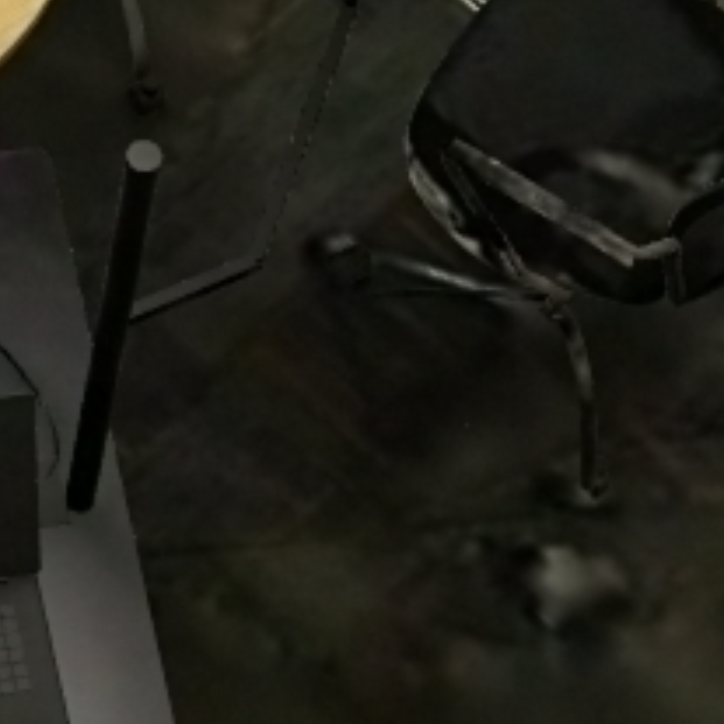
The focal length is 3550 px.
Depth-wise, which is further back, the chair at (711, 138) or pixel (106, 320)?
The chair at (711, 138)
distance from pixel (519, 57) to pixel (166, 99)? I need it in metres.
0.64 meters
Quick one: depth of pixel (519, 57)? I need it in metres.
4.91 meters
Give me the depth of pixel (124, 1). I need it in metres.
5.20 meters
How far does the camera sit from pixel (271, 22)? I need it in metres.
5.43 meters
